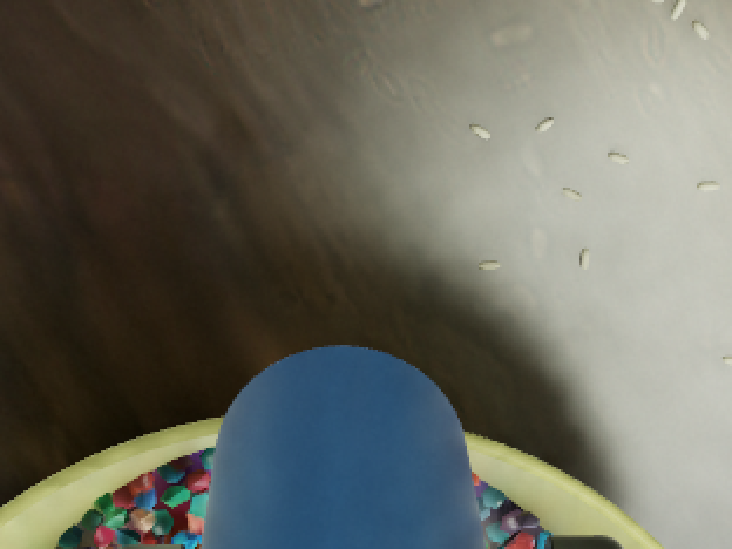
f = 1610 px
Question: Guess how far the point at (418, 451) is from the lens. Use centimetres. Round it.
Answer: 16

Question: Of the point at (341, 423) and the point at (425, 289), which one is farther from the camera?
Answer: point at (425, 289)

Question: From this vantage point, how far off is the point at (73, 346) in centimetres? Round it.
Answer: 34

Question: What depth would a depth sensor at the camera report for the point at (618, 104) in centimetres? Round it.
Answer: 33

